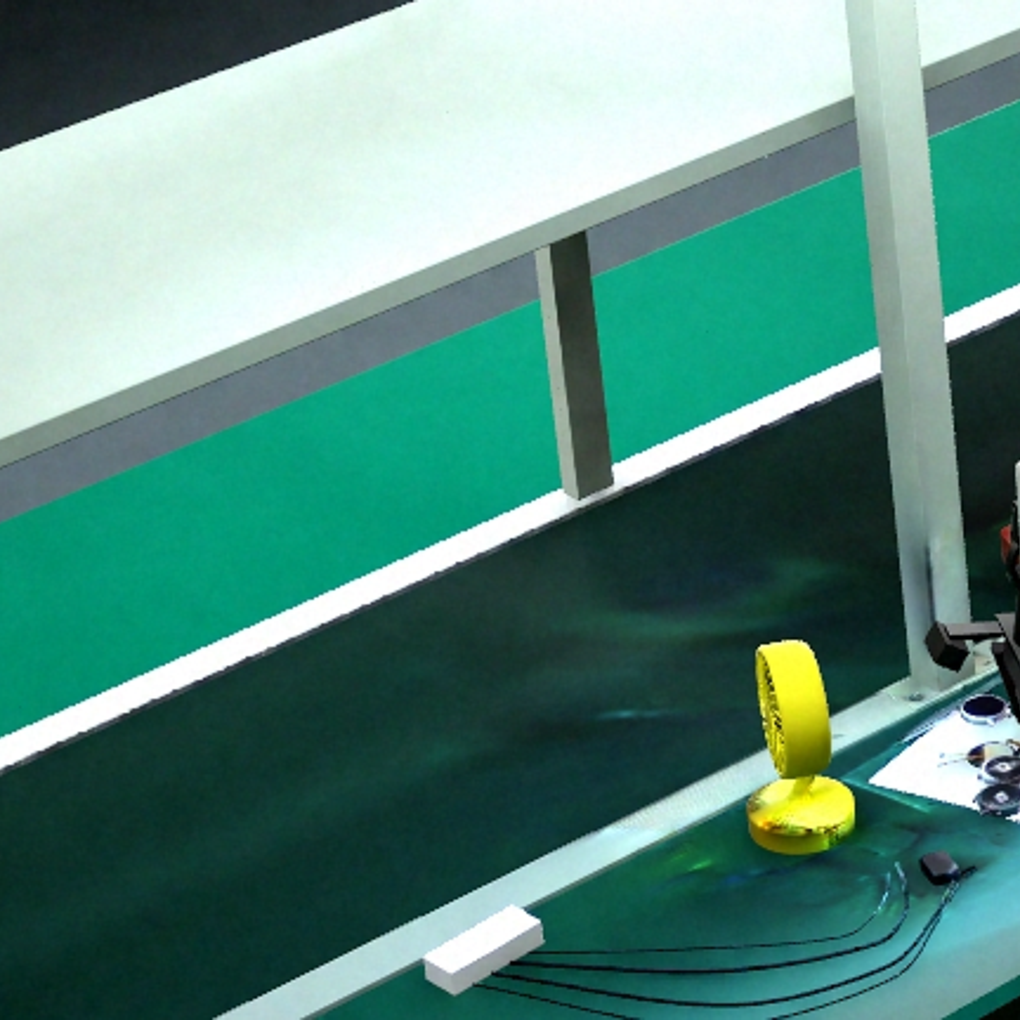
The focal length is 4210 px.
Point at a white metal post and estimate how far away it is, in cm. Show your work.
Location: (919, 303)
Edge pixels: (878, 347), (946, 340)
Size in the image = √((946 - 878)² + (347 - 340)²) = 68 px
True size ≈ 6.1 cm
Distance = focal length × true size / size in the image = 4210 × 6.1 / 68 = 377.7 cm
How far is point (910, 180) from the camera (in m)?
3.645
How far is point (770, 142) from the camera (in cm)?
359.0
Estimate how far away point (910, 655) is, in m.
3.878
